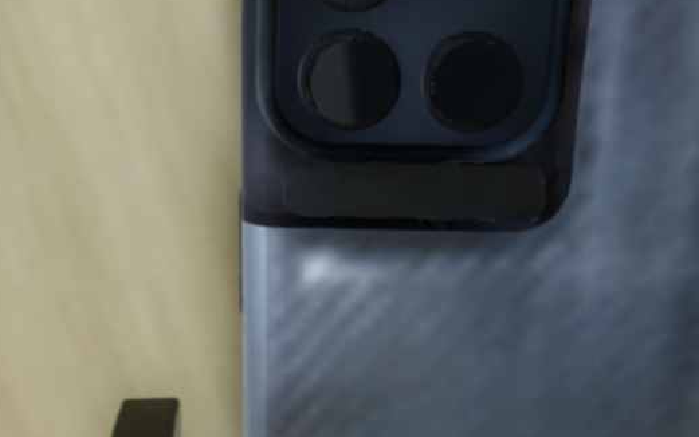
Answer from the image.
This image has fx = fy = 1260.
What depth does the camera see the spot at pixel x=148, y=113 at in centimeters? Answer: 16.5cm
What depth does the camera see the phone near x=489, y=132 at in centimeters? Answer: 15.4cm
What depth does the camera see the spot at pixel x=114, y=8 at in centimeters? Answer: 16.1cm
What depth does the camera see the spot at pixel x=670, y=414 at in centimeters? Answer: 16.6cm
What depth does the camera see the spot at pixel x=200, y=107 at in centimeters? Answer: 16.5cm
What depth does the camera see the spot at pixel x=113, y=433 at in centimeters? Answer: 14.3cm
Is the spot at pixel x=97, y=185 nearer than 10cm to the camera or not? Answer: No
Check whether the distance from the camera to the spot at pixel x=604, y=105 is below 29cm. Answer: Yes
